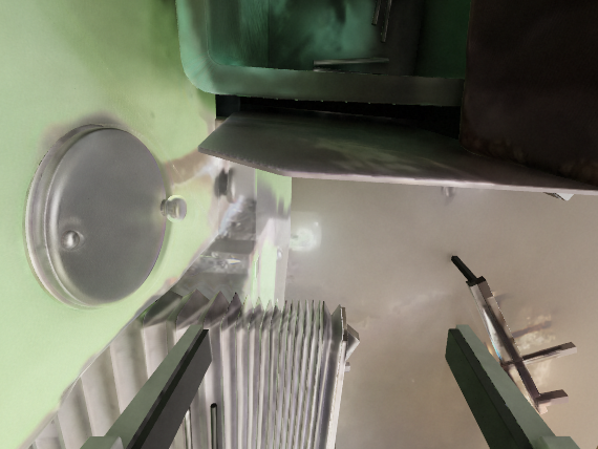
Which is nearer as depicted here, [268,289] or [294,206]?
[268,289]

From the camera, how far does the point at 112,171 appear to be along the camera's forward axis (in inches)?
8.21

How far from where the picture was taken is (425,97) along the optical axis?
0.224 metres

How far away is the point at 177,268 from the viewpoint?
1.062 ft

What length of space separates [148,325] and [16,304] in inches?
5.86

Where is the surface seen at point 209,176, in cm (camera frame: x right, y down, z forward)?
(-9.8, -5.3, 38.2)

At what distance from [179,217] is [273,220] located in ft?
1.031

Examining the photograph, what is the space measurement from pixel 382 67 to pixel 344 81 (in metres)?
0.198

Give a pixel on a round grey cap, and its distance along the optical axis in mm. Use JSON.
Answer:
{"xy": [91, 174], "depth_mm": 192}

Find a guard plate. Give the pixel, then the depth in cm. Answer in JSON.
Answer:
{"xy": [366, 156], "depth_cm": 16.2}

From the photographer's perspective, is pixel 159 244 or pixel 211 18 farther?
pixel 159 244

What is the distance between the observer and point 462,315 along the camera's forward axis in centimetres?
156.8

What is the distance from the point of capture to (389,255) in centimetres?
149.2

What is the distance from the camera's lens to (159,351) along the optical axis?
1.049ft

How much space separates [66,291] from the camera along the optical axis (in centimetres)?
18.2

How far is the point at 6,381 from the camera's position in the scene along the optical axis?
16.3cm

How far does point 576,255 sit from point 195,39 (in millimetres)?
1827

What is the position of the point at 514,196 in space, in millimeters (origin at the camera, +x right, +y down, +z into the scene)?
(936, -120, 1360)

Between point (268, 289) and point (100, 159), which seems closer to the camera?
point (100, 159)
